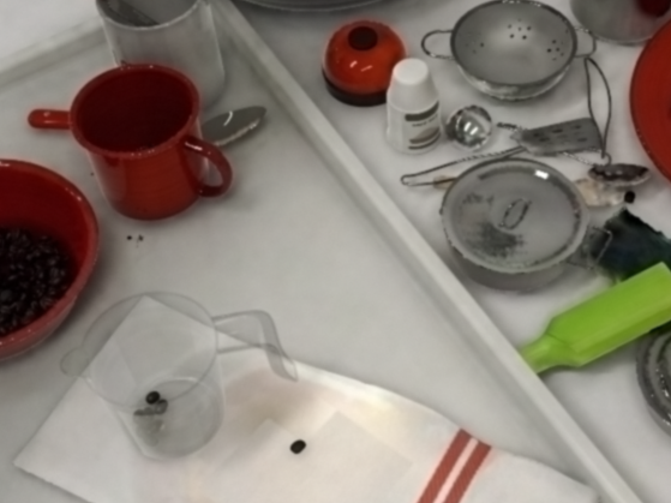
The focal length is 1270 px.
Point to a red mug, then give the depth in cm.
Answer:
[126,106], 94.4 cm

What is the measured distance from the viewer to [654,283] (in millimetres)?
819

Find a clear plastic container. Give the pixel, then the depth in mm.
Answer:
(180, 425), 765 mm

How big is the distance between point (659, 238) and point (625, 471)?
0.571 feet

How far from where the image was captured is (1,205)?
925 millimetres

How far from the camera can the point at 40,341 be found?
864 mm

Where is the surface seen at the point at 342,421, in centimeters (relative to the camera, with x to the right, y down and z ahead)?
(0.5, 10.9, 81.4)

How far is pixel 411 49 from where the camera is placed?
102.8cm

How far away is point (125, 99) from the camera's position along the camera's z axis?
939 millimetres

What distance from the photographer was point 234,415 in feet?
2.702

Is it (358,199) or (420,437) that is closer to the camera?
(420,437)

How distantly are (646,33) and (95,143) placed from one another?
0.435 m

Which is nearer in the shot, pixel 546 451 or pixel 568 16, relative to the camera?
pixel 546 451

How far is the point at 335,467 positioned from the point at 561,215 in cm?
23.3

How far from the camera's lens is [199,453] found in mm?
810

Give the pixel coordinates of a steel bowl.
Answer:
[499,72]

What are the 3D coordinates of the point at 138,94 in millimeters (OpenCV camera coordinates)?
(-144, -115, 939)

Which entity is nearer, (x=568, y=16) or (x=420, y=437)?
(x=420, y=437)

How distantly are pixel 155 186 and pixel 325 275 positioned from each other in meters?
0.135

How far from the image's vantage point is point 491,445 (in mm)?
798
